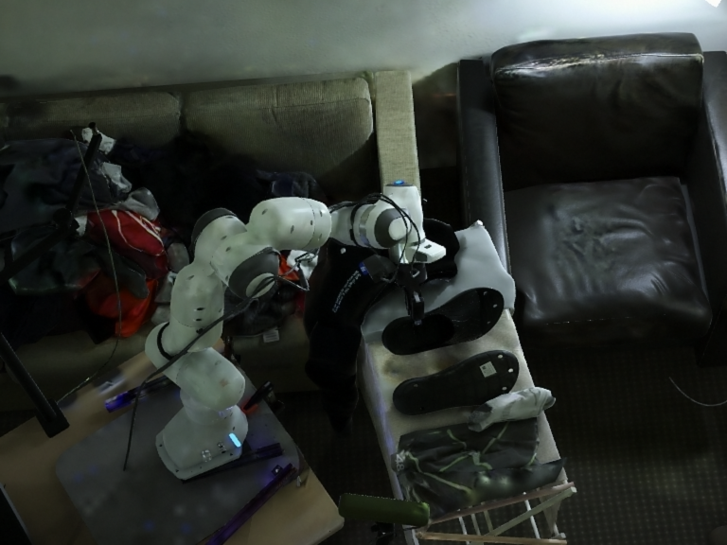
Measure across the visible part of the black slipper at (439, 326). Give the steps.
Real size ≈ 29.9 cm
Opposite edges: (387, 349), (504, 300)
Size in the image = √((504 − 387)² + (349 − 300)²) = 127 px
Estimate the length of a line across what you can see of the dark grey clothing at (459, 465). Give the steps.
Real size ≈ 33.4 cm
Opposite edges: (400, 489), (538, 434)
Size in the image = √((538 − 400)² + (489 − 434)²) = 149 px
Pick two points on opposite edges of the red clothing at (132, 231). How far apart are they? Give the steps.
Real size ≈ 24.7 cm
Opposite edges: (105, 208), (168, 261)
Size in the image = √((168 − 105)² + (261 − 208)²) = 82 px
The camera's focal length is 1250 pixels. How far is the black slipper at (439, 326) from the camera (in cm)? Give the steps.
Distance from the camera = focal length × real size / size in the image = 1250 × 29.9 / 127 = 294.3 cm
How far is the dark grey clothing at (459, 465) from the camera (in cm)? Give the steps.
Distance from the camera = focal length × real size / size in the image = 1250 × 33.4 / 149 = 280.2 cm
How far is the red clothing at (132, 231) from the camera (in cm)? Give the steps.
Distance from the camera = focal length × real size / size in the image = 1250 × 24.7 / 82 = 376.5 cm
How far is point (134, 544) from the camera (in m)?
2.933
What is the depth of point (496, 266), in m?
3.063
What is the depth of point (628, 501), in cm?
382.0
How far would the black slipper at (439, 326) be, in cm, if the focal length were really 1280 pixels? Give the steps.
Distance from the camera = focal length × real size / size in the image = 1280 × 29.9 / 127 = 301.4 cm
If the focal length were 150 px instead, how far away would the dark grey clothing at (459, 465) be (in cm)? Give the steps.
Distance from the camera = focal length × real size / size in the image = 150 × 33.4 / 149 = 33.6 cm
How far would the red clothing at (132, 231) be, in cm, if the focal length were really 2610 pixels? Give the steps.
Distance from the camera = focal length × real size / size in the image = 2610 × 24.7 / 82 = 786.2 cm
